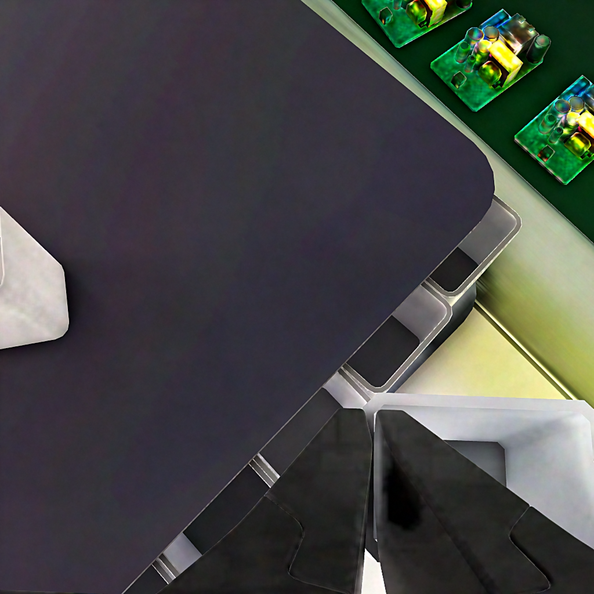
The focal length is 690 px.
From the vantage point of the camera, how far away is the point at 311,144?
21.8 centimetres

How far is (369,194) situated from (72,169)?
3.65 inches

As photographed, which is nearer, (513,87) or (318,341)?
(318,341)

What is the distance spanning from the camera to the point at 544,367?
0.844 ft

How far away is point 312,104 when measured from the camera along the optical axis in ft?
0.727

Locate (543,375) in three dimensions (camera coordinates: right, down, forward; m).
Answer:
(0.091, 0.029, 0.257)

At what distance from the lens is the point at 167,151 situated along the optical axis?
21.7 cm

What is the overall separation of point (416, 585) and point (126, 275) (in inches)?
5.87

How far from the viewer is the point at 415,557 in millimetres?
78

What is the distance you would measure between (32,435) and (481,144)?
0.201 meters

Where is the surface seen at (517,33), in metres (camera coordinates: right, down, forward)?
(0.097, -0.115, 0.302)

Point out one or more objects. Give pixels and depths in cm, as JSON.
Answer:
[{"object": "green circuit board", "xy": [561, 127], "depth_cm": 29.0}]

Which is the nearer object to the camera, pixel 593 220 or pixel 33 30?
pixel 33 30

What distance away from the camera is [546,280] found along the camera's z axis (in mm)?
266

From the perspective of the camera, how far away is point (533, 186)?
0.965 feet

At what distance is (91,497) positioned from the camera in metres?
0.189

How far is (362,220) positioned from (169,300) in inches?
2.47

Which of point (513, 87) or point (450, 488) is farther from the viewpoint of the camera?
point (513, 87)
